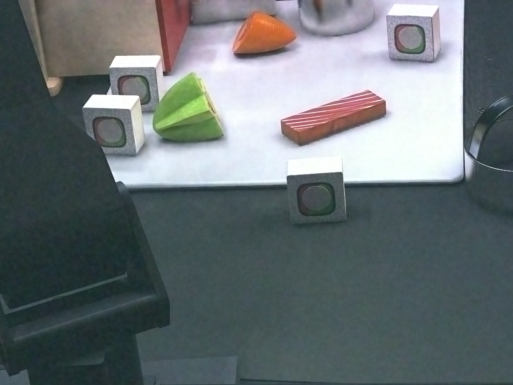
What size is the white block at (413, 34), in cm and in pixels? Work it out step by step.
True span ≈ 4.2 cm
Edge pixels: (413, 5), (413, 60)
Span in the image = 60 - 5 = 55 px
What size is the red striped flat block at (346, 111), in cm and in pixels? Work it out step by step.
True span ≈ 7.8 cm
Edge pixels: (283, 134), (383, 99)
Span in the image = √((383 - 283)² + (134 - 99)²) = 106 px
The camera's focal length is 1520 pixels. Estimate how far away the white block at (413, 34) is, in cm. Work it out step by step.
Distance = focal length × true span / span in the image = 1520 × 4.2 / 55 = 116.1 cm
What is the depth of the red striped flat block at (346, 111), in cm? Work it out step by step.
Distance = focal length × true span / span in the image = 1520 × 7.8 / 106 = 111.8 cm
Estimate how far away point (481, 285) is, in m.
0.916
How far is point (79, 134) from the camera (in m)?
0.750
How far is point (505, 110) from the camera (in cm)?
96.8
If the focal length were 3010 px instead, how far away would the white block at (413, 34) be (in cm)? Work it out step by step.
Distance = focal length × true span / span in the image = 3010 × 4.2 / 55 = 229.9 cm
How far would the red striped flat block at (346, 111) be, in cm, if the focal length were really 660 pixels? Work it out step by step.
Distance = focal length × true span / span in the image = 660 × 7.8 / 106 = 48.6 cm
